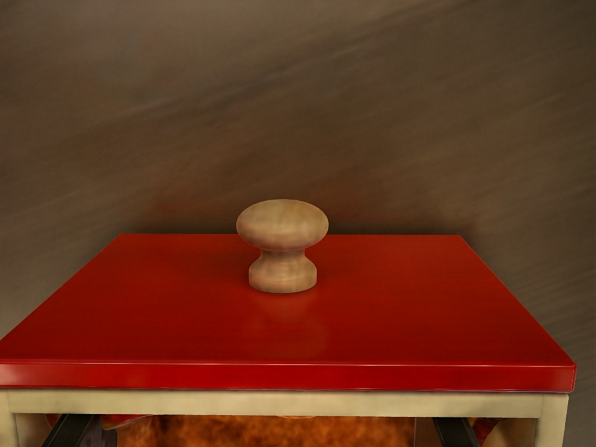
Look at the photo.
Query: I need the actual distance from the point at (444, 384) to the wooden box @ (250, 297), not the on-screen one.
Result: About 5.1cm.
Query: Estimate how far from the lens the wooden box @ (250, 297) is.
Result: Its depth is about 14.2cm.
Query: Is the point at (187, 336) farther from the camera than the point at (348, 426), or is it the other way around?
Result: The point at (348, 426), it's more distant.
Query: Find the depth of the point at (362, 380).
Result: Depth: 11.2cm.
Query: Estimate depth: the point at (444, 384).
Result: Its depth is about 11.2cm.
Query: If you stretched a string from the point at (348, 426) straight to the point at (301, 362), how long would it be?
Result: It's about 4.0cm.
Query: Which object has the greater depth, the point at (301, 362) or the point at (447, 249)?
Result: The point at (447, 249) is farther.
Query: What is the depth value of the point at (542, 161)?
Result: Looks like 19.8cm.
